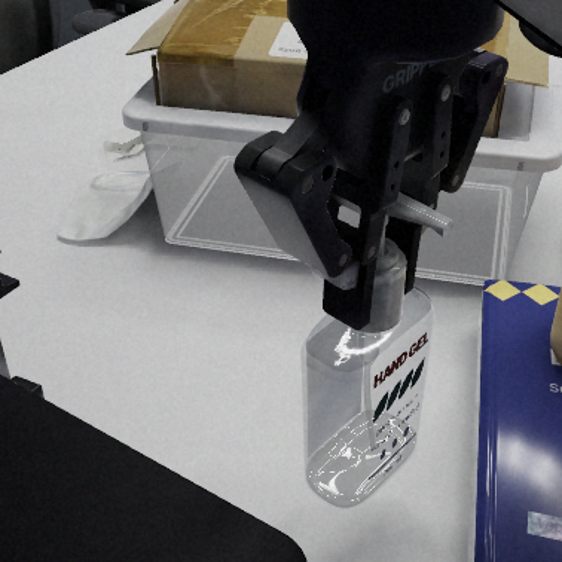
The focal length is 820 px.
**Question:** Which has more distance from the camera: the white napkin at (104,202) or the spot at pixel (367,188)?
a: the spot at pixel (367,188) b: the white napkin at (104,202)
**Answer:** b

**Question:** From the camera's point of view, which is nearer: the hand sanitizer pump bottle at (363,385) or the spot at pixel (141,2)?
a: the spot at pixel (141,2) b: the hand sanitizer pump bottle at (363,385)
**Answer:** b

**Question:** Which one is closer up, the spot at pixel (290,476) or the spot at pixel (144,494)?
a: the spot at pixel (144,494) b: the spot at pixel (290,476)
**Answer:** a

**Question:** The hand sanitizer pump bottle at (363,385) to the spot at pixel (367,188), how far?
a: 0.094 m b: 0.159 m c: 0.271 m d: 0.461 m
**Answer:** a

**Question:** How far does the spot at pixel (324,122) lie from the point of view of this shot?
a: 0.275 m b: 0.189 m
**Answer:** a

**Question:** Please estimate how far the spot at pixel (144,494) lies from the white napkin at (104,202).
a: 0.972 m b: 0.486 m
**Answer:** b

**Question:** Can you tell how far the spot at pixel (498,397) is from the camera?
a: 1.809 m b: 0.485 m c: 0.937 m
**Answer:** b

